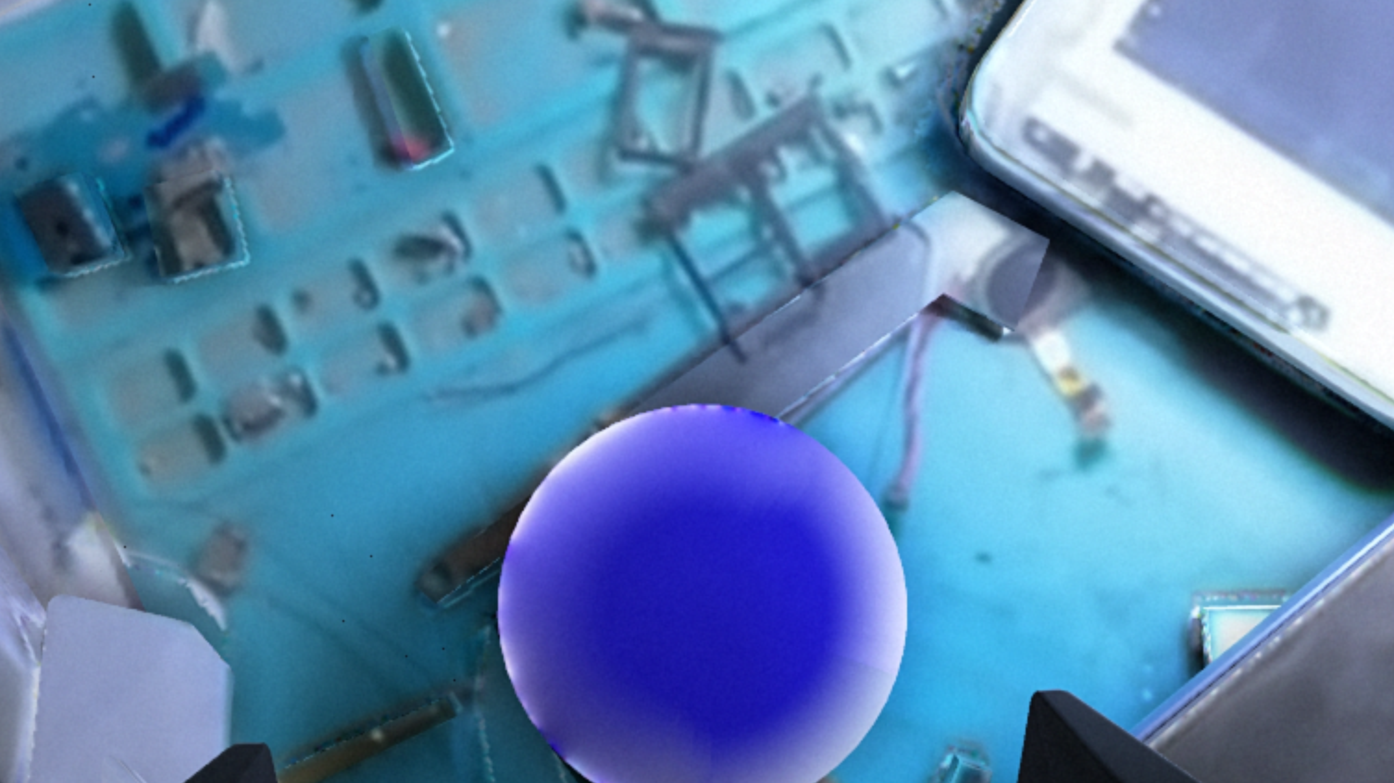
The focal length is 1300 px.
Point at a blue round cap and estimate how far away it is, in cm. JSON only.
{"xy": [697, 685], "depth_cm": 15.6}
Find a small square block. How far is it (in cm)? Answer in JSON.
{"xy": [204, 241], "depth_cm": 17.6}
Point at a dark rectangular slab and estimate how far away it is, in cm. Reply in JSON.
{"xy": [1320, 582], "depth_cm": 15.9}
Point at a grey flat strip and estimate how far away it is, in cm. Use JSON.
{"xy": [937, 254], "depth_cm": 17.1}
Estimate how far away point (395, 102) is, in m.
0.175
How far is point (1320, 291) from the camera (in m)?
0.158
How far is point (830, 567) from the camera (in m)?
0.157
